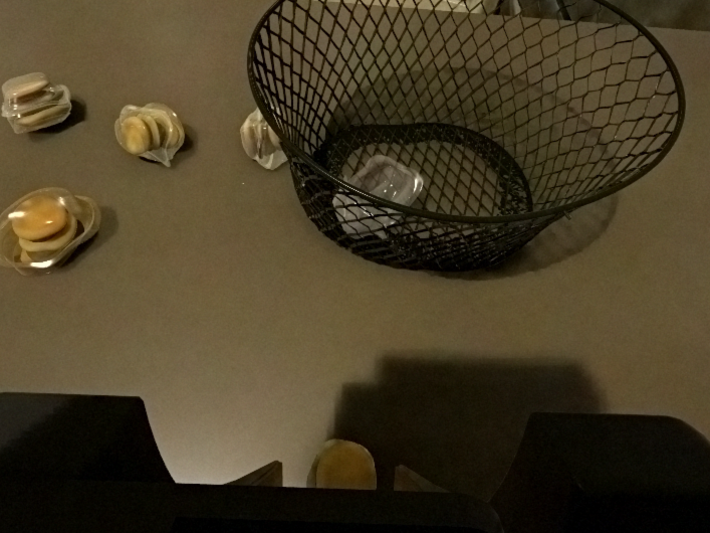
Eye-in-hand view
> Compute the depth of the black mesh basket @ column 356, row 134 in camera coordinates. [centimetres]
About 28.4 centimetres from the camera.
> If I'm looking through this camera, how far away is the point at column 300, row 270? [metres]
I'd say 0.241 metres.
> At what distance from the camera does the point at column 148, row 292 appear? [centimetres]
The point at column 148, row 292 sits about 23.0 centimetres away.
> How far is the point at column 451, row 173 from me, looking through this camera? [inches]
About 11.0 inches.
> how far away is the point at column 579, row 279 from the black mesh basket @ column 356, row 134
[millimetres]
It comes to 171 millimetres.
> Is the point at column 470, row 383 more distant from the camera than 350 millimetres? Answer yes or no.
No
